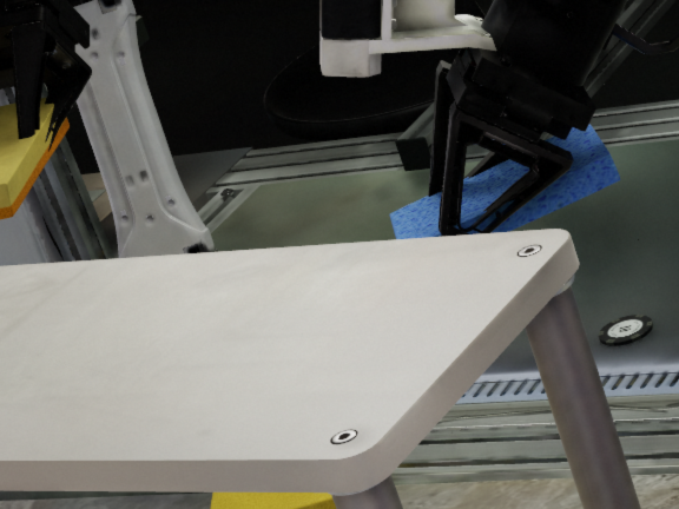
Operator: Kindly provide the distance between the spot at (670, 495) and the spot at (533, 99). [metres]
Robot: Roughly 0.42 m.
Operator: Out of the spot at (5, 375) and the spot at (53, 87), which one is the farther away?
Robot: The spot at (53, 87).
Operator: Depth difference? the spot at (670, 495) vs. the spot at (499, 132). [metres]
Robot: Roughly 0.33 m.
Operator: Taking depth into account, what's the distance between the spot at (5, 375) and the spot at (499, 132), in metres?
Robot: Roughly 0.28 m.
